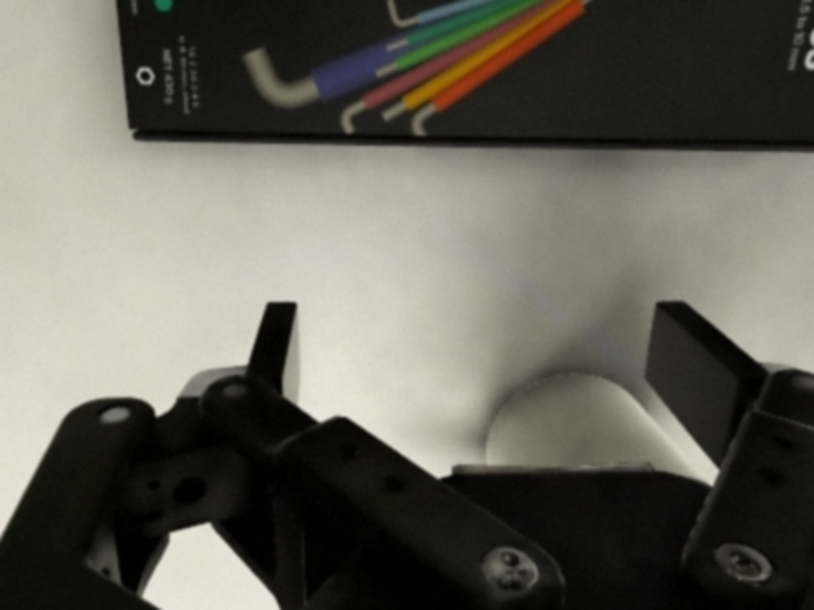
Operator: In gripper coordinates, how is the point at (x=678, y=210) offset from the fingertips? (Unit: m) Just the number. Count right and up and forward as positive.
Robot: +0.097, +0.002, +0.087
